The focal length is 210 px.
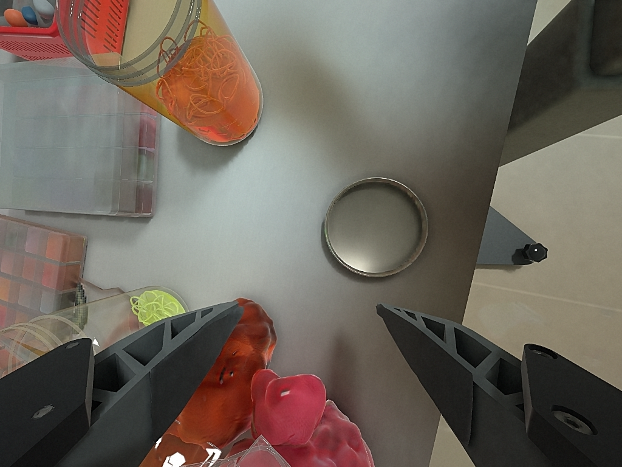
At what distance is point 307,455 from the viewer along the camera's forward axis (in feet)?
0.410

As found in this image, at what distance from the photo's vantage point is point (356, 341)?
7.29 inches

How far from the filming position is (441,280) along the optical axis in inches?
6.80

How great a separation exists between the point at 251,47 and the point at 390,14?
13.0 centimetres

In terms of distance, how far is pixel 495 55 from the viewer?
0.165m

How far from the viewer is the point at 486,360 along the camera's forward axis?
0.211ft

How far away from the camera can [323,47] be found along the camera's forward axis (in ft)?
0.622

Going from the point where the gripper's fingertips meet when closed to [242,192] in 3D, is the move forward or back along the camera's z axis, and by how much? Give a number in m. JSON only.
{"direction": "forward", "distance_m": 0.082}

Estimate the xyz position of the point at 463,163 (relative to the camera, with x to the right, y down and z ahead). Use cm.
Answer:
(12.6, -5.8, 17.0)

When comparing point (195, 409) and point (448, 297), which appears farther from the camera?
point (448, 297)

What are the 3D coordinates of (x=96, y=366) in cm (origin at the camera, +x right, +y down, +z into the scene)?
(-6.3, 3.9, 6.0)

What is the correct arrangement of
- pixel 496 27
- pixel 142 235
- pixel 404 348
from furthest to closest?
1. pixel 142 235
2. pixel 496 27
3. pixel 404 348

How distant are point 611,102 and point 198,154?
49.4cm

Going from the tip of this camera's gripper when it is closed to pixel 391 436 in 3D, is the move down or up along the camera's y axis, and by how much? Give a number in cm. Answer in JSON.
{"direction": "down", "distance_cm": 13.3}

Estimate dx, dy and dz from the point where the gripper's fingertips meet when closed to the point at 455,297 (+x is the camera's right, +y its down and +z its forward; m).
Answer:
(0.122, 0.008, 0.049)

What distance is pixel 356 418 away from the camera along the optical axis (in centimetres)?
18.5

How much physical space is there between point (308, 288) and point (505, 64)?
24.6cm

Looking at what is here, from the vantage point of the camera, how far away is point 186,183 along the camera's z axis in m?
0.215

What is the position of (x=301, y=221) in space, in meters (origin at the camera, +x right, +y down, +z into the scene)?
(-0.009, -0.011, 0.194)

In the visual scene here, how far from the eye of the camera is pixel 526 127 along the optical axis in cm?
32.0

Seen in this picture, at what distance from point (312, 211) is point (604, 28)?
0.365m

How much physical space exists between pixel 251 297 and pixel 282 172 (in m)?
0.126

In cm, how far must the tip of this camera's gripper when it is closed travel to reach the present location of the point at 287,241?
8.5

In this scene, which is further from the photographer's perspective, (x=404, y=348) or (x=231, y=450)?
(x=231, y=450)

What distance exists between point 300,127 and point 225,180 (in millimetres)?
91

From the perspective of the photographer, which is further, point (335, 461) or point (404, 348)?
point (335, 461)

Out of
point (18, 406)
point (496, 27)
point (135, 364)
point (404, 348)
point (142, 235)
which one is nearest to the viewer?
point (18, 406)
